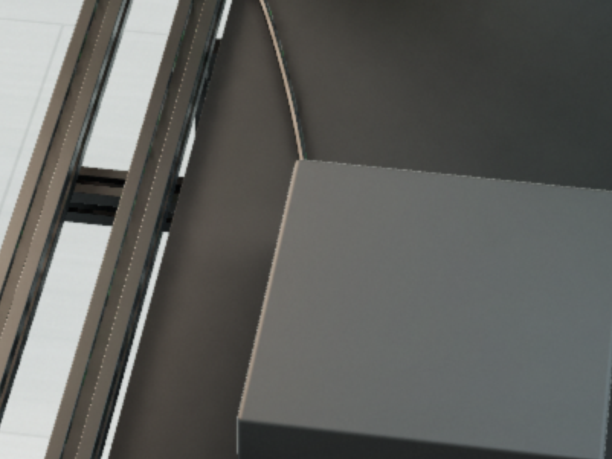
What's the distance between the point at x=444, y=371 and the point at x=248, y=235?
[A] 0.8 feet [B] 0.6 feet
[A] 0.8 feet

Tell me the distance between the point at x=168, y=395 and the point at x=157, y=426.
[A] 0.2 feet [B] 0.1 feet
[B] 0.1 feet

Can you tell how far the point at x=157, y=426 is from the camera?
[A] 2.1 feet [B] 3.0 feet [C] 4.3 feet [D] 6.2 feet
[D] 6.2 feet

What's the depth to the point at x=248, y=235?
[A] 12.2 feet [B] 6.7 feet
[B] 6.7 feet

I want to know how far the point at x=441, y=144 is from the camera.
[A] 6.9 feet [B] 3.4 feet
[A] 6.9 feet

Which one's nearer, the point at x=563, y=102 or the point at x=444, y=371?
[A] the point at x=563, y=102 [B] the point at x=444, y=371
[B] the point at x=444, y=371

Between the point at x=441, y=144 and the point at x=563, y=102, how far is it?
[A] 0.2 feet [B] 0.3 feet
[B] 0.3 feet

